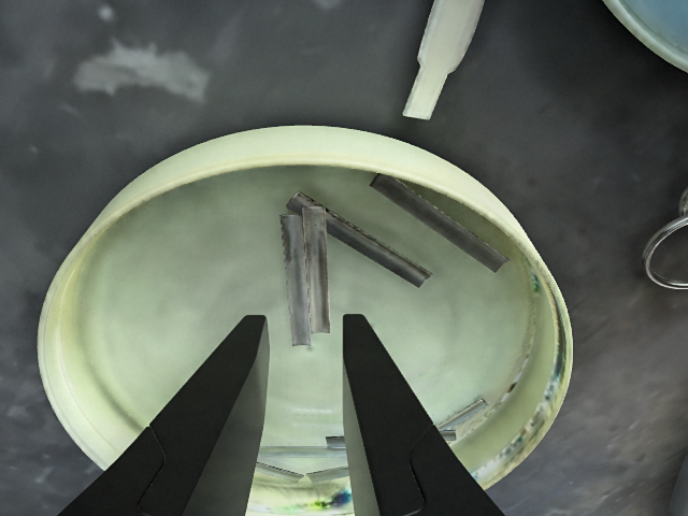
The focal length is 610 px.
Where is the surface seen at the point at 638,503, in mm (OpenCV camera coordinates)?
(87, 73, 179)

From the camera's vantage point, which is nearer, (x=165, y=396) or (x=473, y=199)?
(x=473, y=199)

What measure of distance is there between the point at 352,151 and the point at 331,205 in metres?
0.019

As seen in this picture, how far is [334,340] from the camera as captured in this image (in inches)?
5.32

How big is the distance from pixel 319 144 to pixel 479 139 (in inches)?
1.23

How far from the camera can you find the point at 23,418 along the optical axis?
153 millimetres

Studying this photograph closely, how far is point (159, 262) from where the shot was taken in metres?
0.122

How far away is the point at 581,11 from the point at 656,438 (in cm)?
11.7

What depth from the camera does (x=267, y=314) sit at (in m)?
0.131

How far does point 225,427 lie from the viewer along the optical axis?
0.289 ft

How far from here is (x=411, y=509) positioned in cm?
7.3

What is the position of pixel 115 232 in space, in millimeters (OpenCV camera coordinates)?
(-44, -5, 118)

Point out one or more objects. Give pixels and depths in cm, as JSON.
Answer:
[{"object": "strip", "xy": [298, 453], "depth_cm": 15.7}, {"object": "grey strips", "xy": [456, 420], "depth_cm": 15.0}, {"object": "thin silver ring", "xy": [650, 273], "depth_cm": 12.6}]

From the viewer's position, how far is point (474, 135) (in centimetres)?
11.1

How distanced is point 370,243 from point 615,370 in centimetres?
7.3

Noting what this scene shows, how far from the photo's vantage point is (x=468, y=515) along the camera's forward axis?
7.2cm

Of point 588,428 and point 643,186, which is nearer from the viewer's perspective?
point 643,186

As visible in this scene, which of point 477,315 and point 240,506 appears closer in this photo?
point 240,506
